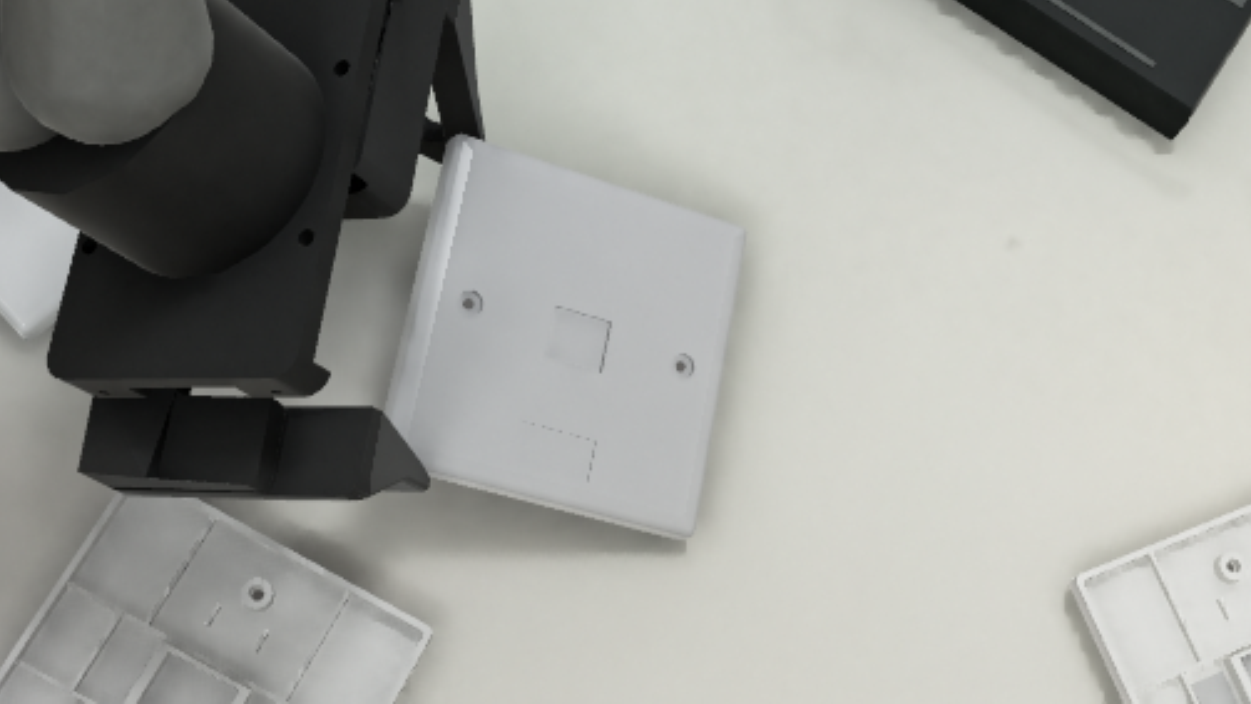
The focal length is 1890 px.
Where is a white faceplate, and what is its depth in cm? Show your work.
Pixel: (595, 361)
Opposite edges: (531, 502), (607, 181)
Apparent size = √((607 − 531)² + (502 − 181)²) = 330 px
True size ≈ 8.8 cm
Depth = focal length × true size ÷ apparent size = 1890 × 8.8 ÷ 330 = 50.4 cm
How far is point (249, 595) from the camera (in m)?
0.485
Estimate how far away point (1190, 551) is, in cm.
52.2
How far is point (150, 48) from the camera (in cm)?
35.1
